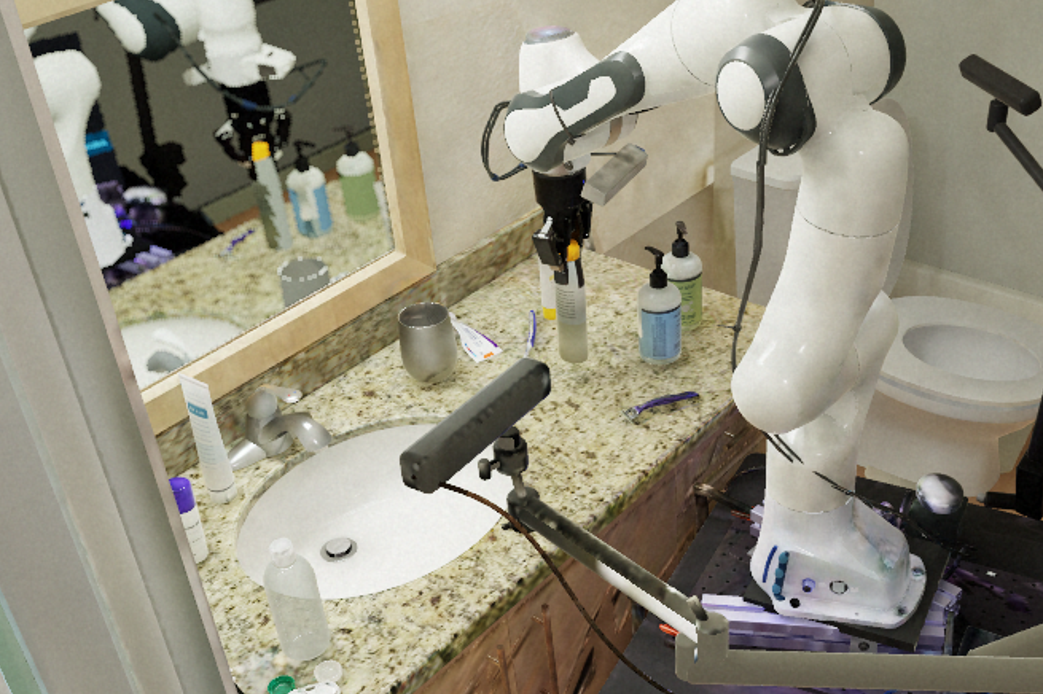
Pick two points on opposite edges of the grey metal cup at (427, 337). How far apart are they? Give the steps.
Real span ≈ 12.7 cm
Edge pixels: (424, 302), (431, 383)
Span in pixels = √((431 − 424)² + (383 − 302)²) = 81 px
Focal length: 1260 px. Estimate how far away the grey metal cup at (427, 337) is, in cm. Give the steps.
Depth = focal length × real span / span in pixels = 1260 × 12.7 / 81 = 197.6 cm
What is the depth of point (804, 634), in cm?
160.1
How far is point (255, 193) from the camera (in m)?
1.772
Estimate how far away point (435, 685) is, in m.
1.589
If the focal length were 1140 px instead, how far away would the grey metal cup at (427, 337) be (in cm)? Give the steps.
Depth = focal length × real span / span in pixels = 1140 × 12.7 / 81 = 178.7 cm
